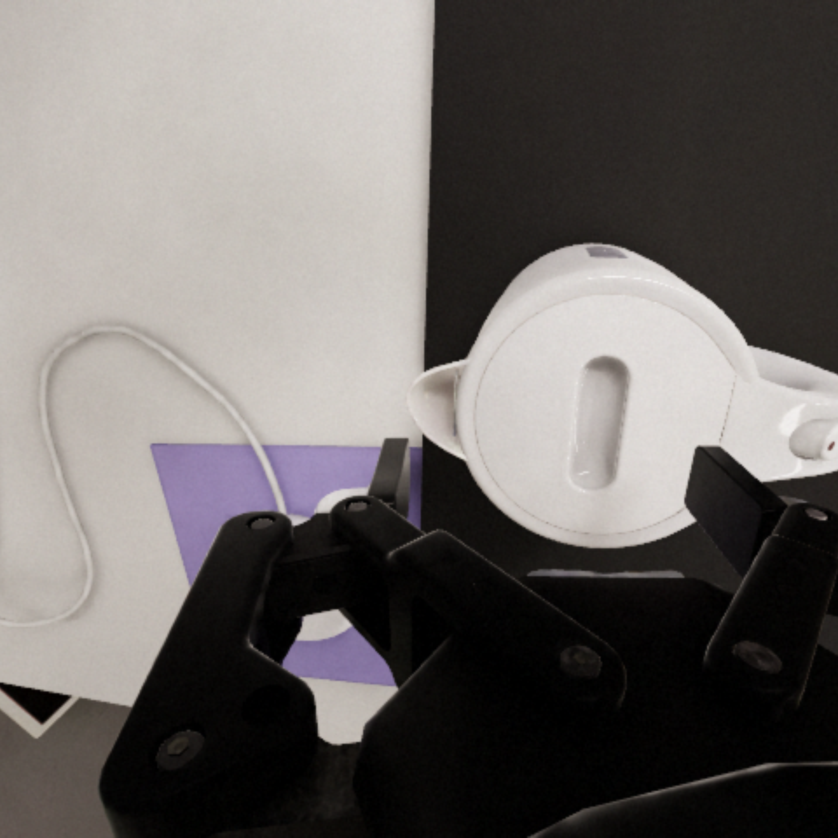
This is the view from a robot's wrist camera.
Vertical offset of the white kettle @ (556,367) w.r.t. gripper axis, tool frame. In centimeters, please. 1.7 cm up.
How much up or down, in tool terms, separates the jaws' aim from the point at (561,28), in centimeters? 17.1 cm up.
gripper cam: up or down to line up with the point at (419,110)? Up.
For pointing straight at the point at (350,467), is the needed shift up or down in the camera frame? Down.
What distance along the pointing axis separates the jaws from the white kettle @ (556,367), in centimeters? 4.0 cm.
I need to line up with the point at (419,110). How far sideways, in centimeters? 5.1 cm to the left.
